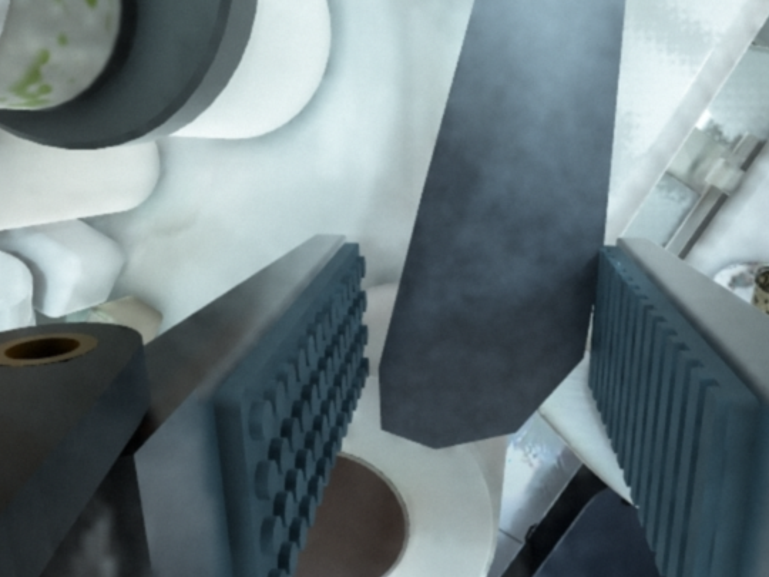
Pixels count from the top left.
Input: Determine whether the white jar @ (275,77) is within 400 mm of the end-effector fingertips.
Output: yes
